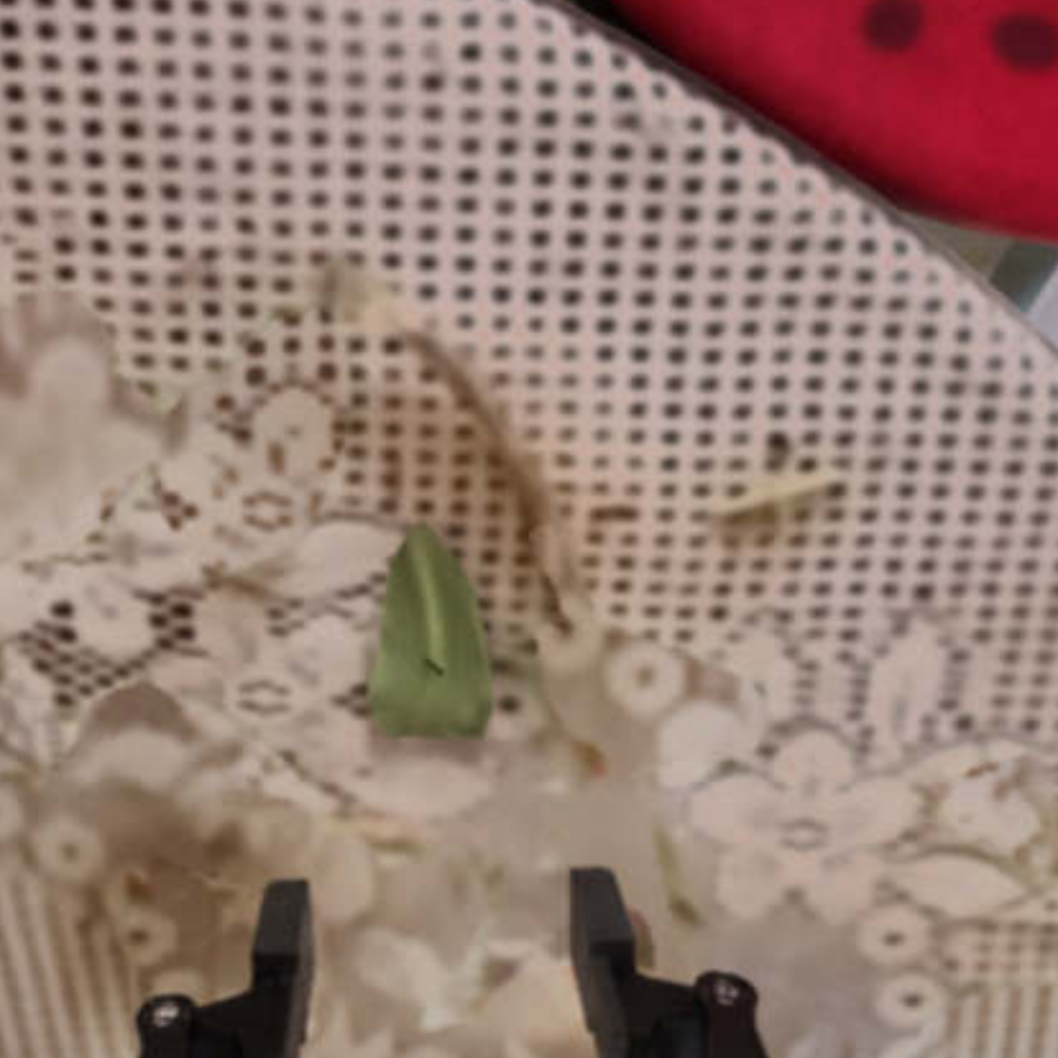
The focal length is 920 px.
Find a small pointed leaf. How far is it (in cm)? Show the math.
Location: (456, 686)
Edges: (380, 628), (482, 628)
Size in the image = 482 - 380 = 102 px
Physical size ~ 2.6 cm
Distance = focal length * physical size / size in the image = 920 * 2.6 / 102 = 23.5 cm
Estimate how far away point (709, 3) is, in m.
0.20
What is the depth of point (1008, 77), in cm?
20.7
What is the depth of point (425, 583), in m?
0.23
